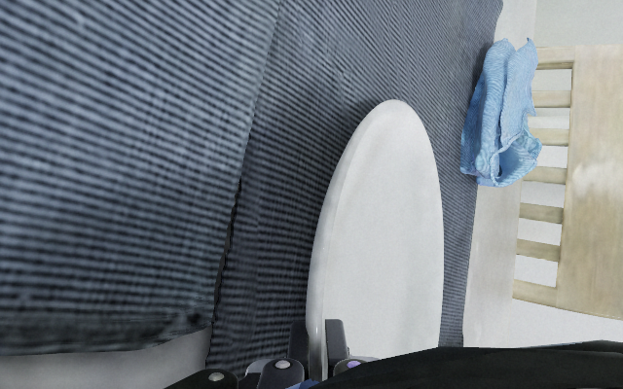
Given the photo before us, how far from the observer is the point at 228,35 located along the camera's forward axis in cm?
17.3

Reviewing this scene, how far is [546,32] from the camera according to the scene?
1.83 m

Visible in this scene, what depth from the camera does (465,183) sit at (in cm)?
43.4

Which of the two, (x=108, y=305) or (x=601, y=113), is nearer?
(x=108, y=305)

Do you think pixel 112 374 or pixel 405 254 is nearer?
pixel 112 374

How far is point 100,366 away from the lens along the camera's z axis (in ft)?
0.47

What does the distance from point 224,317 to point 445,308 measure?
0.27 metres

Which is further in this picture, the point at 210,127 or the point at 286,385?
the point at 210,127

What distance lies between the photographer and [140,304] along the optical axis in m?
0.15

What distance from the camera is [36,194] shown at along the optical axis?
122 millimetres

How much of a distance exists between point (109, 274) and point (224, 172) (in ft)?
0.17

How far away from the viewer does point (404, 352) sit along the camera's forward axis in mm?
299

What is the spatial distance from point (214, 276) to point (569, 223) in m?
0.73

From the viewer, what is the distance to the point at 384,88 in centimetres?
28.7

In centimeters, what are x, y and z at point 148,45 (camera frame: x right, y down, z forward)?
(-5.0, -4.6, 14.7)

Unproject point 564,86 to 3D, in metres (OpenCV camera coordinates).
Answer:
(0.931, -0.400, 1.760)

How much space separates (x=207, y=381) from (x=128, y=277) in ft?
0.13
